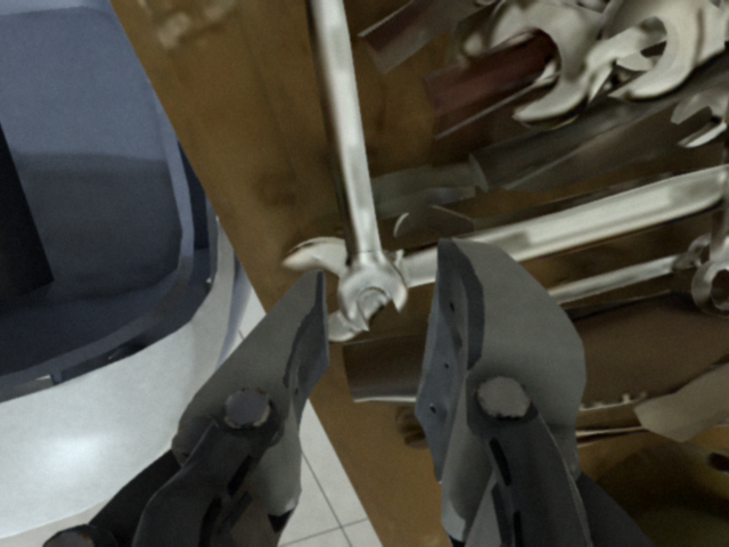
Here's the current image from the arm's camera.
Query: For this image, determine the depth of the surface at (297, 343).
A: 0.03 metres
B: 0.10 metres
C: 0.20 metres
D: 0.05 metres
Result: B
Query: Figure out the depth difference between the surface at (368, 344) and the closer long silver wrench at (693, 188)
A: 0.12 metres
B: 0.08 metres
C: 0.06 metres
D: 0.04 metres
Result: D
Query: Seen from the camera, which is farther off, the surface at (477, 408) or the surface at (437, 75)?
A: the surface at (477, 408)
B: the surface at (437, 75)
Result: B
Query: How far back from the lens is the surface at (253, 507)?
A: 0.08 metres
B: 0.11 metres
Result: A
Query: In the actual world, the surface at (477, 408) is how far from the long silver wrench at (693, 188)?
A: 0.16 metres
B: 0.09 metres
Result: A
Query: Camera distance of the surface at (185, 315)?
A: 0.26 metres
B: 0.48 metres
Result: B
Query: Where along the depth axis is the surface at (706, 27), counting from the camera?
A: 0.30 metres
B: 0.09 metres
C: 0.16 metres
Result: C
Query: The surface at (437, 75) to the surface at (185, 315), how far?
A: 1.28 metres
B: 0.38 metres
C: 0.21 metres
D: 0.70 metres
Result: B
